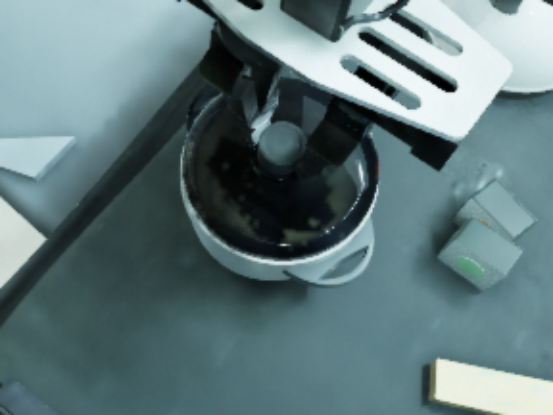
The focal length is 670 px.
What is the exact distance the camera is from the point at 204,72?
12.58 inches

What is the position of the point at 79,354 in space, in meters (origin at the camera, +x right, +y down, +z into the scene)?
(-0.123, 0.092, 0.403)

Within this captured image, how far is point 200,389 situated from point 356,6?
244 mm

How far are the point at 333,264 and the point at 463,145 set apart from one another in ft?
0.514

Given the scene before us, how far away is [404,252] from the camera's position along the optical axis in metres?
0.455

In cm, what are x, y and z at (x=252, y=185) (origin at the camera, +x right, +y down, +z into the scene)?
(-1.5, -1.2, 38.2)

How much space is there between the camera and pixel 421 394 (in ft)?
1.375

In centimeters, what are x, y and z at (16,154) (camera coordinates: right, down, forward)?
(-27.1, -5.5, 67.9)

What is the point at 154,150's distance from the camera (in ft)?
1.524

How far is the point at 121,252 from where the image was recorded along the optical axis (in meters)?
0.432

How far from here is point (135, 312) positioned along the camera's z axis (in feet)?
1.371

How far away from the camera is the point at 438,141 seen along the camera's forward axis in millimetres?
273

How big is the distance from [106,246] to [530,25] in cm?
30.5

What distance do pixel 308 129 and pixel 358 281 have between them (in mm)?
109

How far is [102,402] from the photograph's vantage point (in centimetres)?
39.4

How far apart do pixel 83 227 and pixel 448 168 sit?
251 millimetres

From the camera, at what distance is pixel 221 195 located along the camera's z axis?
0.379m
